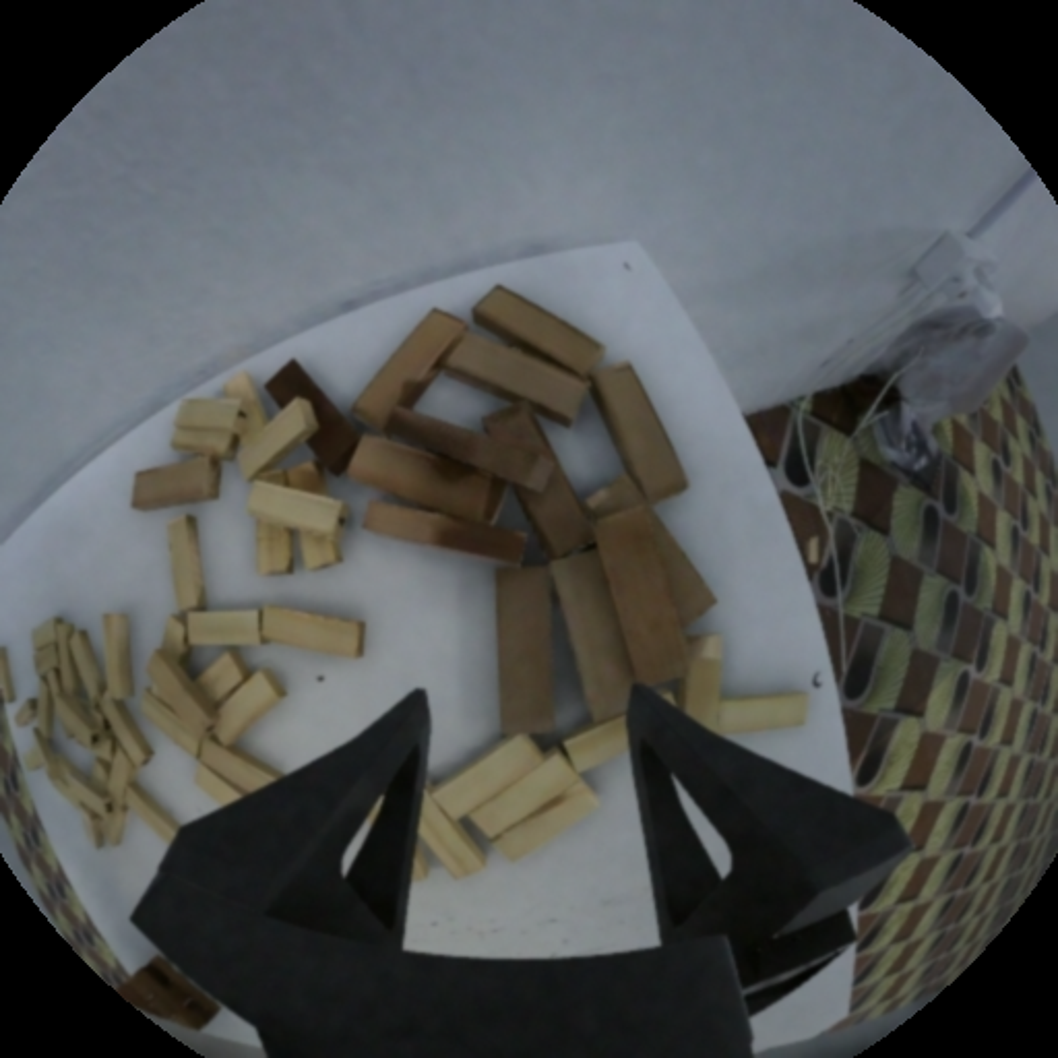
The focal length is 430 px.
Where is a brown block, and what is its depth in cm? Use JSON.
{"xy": [513, 631], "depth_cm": 17.0}
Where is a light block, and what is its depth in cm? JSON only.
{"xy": [298, 424], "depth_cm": 17.2}
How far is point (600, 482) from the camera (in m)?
0.19
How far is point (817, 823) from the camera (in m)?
0.04
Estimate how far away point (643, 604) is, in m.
0.16
